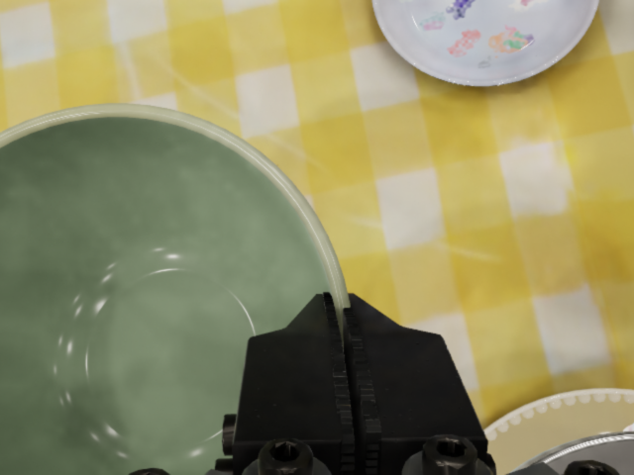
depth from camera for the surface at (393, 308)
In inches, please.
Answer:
10.8 inches.
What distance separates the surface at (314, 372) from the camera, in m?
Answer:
0.088 metres.
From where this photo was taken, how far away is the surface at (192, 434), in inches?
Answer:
6.3 inches.
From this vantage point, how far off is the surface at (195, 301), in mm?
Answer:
168 millimetres.
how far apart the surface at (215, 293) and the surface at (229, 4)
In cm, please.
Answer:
19.1 centimetres.
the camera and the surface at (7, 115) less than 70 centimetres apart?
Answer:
Yep.
